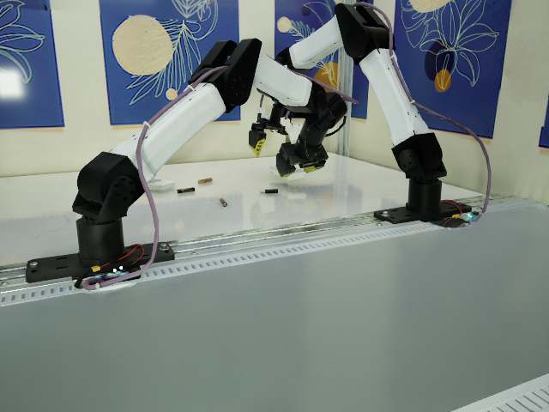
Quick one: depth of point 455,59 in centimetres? roughly 120 centimetres
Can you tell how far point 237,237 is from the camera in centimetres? roughly 80 centimetres
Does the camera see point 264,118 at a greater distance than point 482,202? yes
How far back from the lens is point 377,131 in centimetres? roughly 153 centimetres
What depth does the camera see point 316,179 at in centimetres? roughly 124 centimetres
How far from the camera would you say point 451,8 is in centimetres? roughly 119 centimetres
